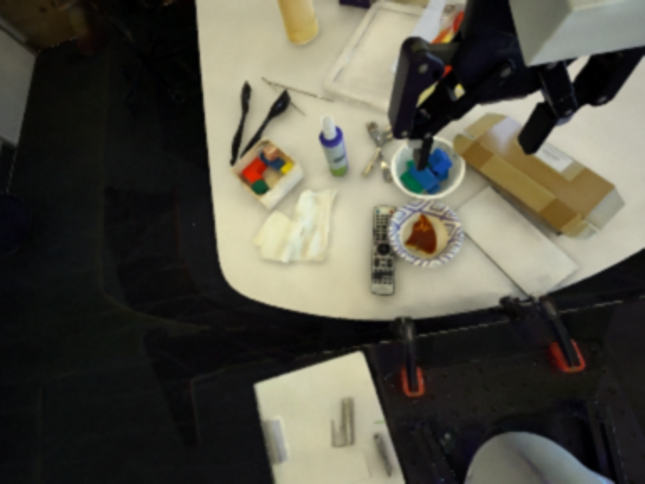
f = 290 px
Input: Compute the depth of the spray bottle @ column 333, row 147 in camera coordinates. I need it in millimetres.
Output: 609mm
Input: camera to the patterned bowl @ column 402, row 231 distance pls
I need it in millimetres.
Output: 663mm
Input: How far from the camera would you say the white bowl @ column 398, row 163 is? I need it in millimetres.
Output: 672mm
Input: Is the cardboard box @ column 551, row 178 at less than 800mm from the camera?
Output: yes
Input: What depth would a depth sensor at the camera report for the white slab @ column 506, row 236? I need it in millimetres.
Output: 615mm
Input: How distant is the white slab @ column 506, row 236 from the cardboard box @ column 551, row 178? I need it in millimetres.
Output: 134mm
